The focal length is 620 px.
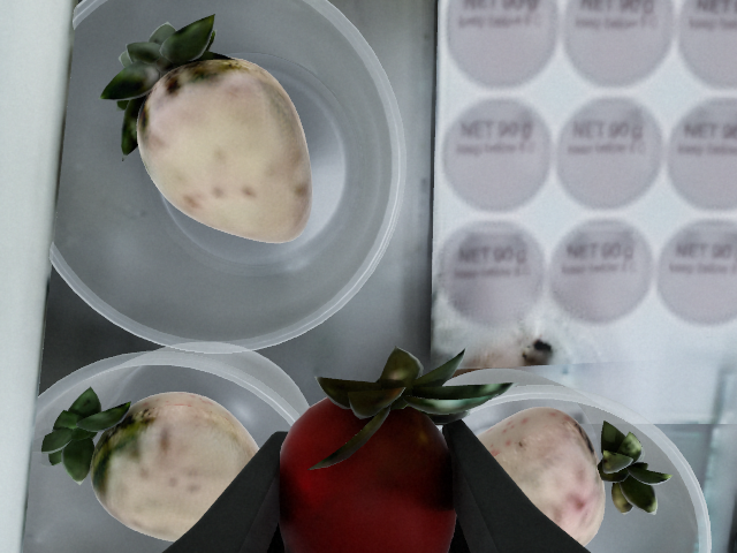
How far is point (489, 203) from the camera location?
0.21 metres

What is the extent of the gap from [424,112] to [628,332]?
0.348ft

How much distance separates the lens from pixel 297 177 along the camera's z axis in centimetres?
18.0

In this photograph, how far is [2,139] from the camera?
14.7 cm

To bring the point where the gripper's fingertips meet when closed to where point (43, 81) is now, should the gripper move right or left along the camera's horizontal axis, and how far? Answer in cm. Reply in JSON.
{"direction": "left", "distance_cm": 7.7}

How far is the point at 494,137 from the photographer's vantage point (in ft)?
0.67

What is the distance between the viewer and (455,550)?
0.324 ft

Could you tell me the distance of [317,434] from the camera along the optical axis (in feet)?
0.30

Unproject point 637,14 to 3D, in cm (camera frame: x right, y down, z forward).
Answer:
(8.9, -8.7, 20.4)

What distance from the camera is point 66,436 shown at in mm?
187

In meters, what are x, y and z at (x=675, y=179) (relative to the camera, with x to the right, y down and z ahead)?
(0.106, -0.034, 0.212)

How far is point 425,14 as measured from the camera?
0.675 feet

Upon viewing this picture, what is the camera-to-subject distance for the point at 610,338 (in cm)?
21.9

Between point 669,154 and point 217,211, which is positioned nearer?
point 217,211

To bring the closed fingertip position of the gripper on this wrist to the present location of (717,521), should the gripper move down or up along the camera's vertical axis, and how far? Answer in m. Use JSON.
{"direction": "down", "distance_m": 0.060}

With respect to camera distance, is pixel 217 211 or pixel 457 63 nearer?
pixel 217 211

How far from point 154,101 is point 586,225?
5.66 inches

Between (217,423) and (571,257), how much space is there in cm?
13.1

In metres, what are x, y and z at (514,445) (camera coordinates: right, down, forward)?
(0.045, 0.052, 0.190)

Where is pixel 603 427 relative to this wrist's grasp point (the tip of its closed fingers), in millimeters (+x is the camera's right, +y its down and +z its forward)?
(70, 13, 68)

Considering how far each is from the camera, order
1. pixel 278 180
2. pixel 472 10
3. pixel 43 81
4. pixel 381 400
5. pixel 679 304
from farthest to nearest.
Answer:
pixel 679 304 → pixel 472 10 → pixel 278 180 → pixel 43 81 → pixel 381 400

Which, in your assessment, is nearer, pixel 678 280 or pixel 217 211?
pixel 217 211

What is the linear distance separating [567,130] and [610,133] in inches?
0.61

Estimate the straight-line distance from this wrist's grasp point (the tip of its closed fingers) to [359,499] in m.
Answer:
0.03

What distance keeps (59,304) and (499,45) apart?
0.18 m

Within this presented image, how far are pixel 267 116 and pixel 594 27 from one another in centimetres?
11.5

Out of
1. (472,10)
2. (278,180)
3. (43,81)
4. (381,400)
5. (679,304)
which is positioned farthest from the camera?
(679,304)
